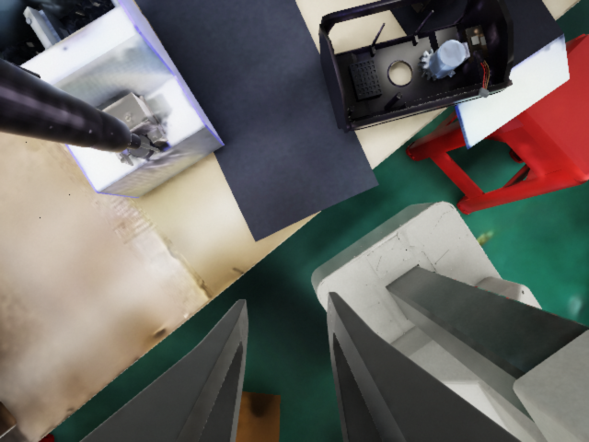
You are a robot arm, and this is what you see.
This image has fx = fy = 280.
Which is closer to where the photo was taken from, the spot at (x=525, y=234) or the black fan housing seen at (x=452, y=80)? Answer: That's the black fan housing seen at (x=452, y=80).
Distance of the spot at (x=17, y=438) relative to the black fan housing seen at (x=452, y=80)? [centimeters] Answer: Around 67.7 cm, point to point.
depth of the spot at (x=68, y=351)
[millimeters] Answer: Looks like 342 mm.
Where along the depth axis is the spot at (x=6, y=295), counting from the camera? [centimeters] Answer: Looks like 33.9 cm.
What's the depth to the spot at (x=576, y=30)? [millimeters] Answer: The camera is 1115 mm from the spot at (x=576, y=30).
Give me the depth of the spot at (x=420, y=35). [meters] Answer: 0.336 m from the camera.
